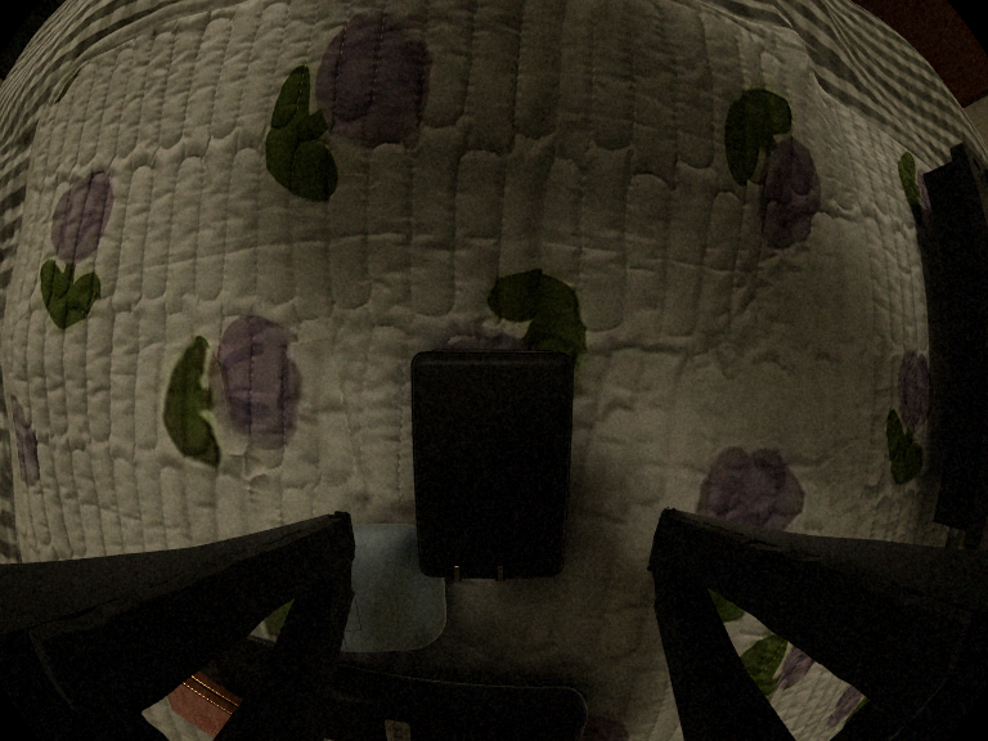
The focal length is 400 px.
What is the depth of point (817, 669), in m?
0.114
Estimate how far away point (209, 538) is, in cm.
13.1
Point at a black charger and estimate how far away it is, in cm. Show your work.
Position in the image: (513, 463)
Opposite edges: (413, 465), (570, 465)
Span in the image = 570 - 413 = 157 px
Actual span ~ 4.3 cm
Distance = focal length * actual span / span in the image = 400 * 4.3 / 157 = 11.0 cm
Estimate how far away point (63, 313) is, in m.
0.106
